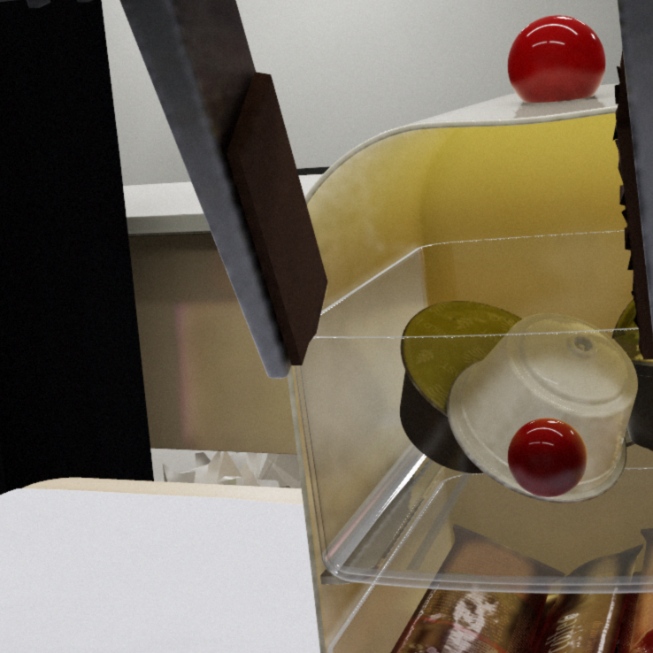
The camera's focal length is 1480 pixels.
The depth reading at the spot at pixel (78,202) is 2.08 metres.
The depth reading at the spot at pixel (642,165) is 0.22 metres.
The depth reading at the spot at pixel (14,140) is 2.06 metres.
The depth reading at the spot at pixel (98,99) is 2.05 metres.
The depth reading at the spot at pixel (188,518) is 0.78 metres.
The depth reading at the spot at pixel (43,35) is 2.03 metres.
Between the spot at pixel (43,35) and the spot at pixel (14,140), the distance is 0.15 metres.
